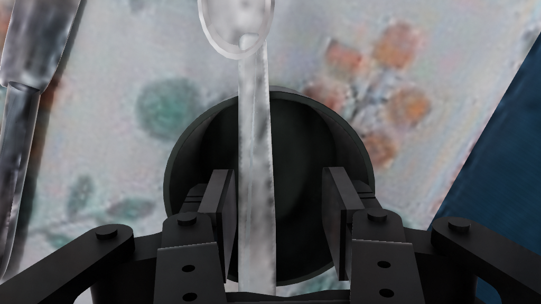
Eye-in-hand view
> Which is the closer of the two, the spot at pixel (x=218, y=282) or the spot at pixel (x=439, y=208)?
It looks like the spot at pixel (x=218, y=282) is nearer.
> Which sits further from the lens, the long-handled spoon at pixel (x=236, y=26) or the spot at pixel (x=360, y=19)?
My answer is the spot at pixel (x=360, y=19).
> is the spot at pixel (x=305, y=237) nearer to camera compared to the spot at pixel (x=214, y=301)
no
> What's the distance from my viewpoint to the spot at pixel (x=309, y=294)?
The depth is 8.9 cm.
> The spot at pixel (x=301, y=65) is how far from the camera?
Maybe 20.4 cm.
